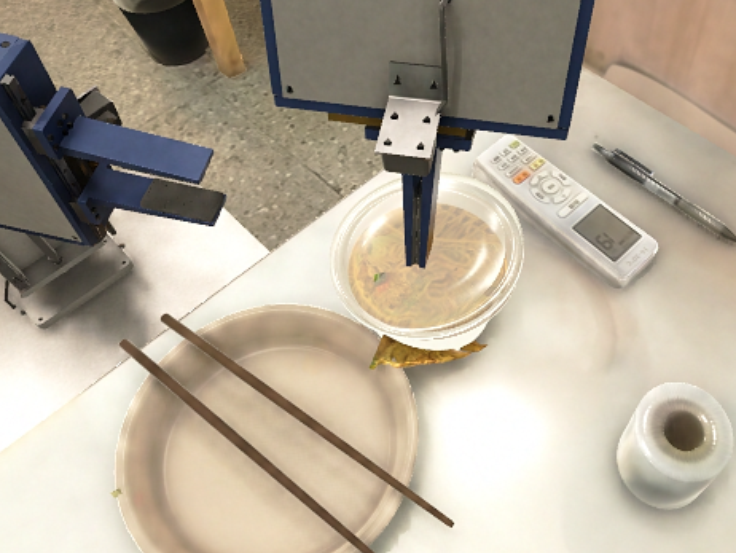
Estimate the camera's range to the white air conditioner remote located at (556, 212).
495 millimeters
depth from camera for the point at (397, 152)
310 millimeters
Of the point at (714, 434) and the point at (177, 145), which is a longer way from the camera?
the point at (177, 145)
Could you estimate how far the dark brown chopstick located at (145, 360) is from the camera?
445 millimeters
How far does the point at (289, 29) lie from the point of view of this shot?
322 millimeters
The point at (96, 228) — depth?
496 millimeters
